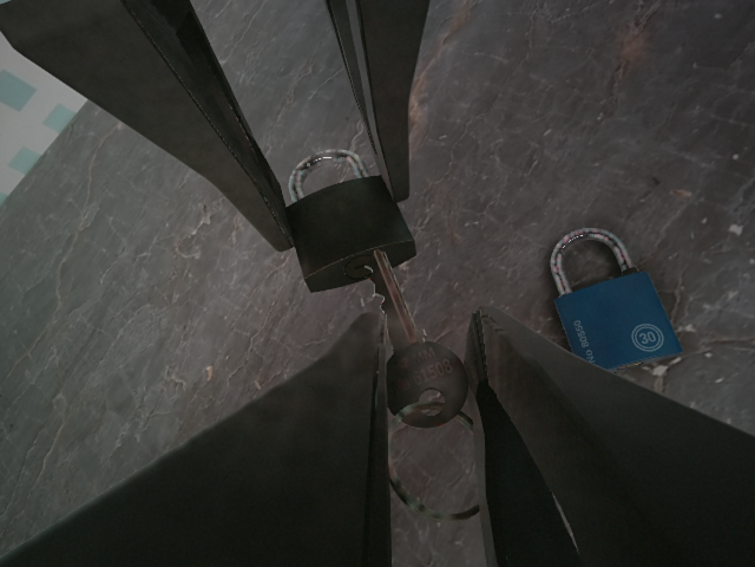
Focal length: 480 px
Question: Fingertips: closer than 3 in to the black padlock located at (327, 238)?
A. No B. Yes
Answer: B. Yes

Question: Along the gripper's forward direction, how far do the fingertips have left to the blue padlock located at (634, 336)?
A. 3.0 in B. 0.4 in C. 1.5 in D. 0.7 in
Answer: A. 3.0 in

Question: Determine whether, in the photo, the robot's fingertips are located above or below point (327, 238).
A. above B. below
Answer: B. below

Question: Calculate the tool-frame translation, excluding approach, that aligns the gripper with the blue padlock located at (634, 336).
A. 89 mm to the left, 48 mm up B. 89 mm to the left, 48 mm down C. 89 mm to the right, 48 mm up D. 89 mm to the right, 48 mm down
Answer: D. 89 mm to the right, 48 mm down

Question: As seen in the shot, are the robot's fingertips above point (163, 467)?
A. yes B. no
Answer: A. yes

